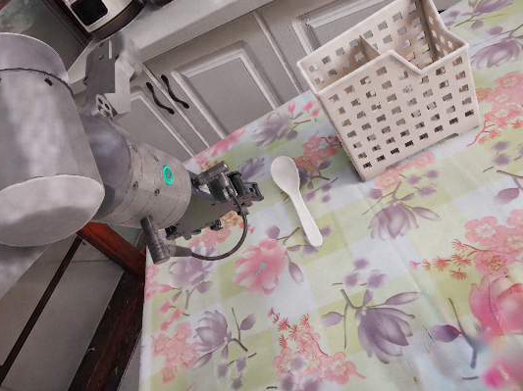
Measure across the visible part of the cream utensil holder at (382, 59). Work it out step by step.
Physical size ≈ 16.5 cm
Opposite edges: (362, 20), (433, 143)
Size in the image = sqrt((433 - 362)^2 + (143 - 20)^2) = 142 px
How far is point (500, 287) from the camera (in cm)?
36.1
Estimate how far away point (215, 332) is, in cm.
50.4
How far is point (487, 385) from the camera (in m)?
0.324
